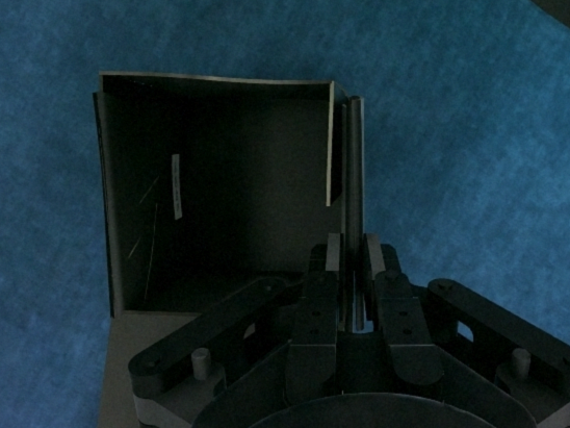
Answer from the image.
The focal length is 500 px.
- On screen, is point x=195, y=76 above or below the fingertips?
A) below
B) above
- B
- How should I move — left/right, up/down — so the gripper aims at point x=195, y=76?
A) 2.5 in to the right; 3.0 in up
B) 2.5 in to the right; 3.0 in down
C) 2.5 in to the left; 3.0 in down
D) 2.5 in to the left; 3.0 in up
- D
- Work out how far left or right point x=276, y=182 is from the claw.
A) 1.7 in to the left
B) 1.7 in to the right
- A
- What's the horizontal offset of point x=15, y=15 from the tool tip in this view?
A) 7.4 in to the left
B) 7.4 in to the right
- A
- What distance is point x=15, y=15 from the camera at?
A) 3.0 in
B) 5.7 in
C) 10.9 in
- C
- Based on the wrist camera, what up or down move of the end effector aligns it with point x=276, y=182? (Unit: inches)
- 0.3 in up
